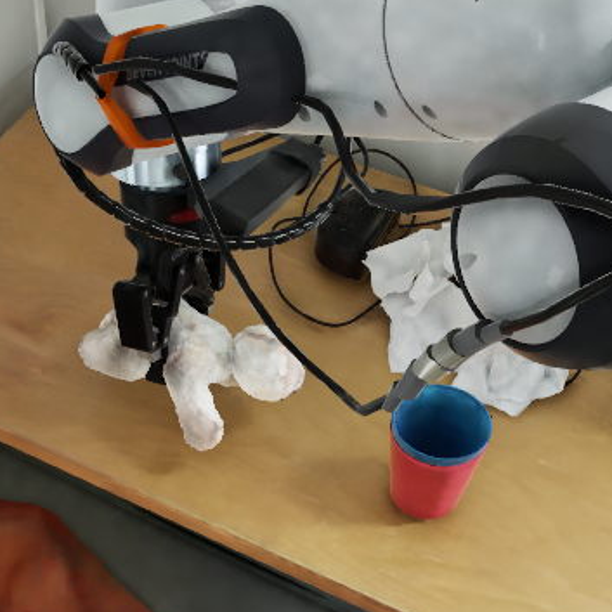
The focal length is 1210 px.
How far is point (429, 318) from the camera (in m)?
1.110
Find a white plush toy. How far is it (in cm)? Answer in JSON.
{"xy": [279, 371], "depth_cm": 96.3}
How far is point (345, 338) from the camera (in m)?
1.119
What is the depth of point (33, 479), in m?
1.304
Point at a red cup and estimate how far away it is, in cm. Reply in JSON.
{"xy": [410, 489], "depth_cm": 96.0}
